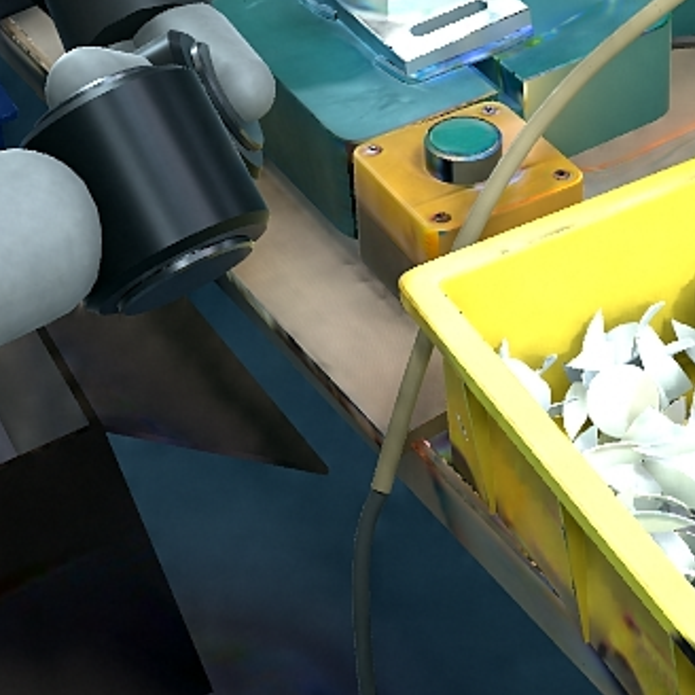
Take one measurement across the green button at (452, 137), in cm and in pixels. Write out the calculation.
Real size ≈ 2.4 cm
Endpoints: (430, 137), (495, 137)
Size in pixels = 495 - 430 = 65 px
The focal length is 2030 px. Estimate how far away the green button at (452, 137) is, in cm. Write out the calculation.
Distance from the camera = focal length · real size / size in pixels = 2030 · 2.4 / 65 = 75.0 cm
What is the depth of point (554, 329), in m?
0.709
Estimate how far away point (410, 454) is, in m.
0.734
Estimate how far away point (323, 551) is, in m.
1.707
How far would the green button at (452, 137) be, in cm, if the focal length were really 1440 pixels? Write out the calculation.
Distance from the camera = focal length · real size / size in pixels = 1440 · 2.4 / 65 = 53.2 cm
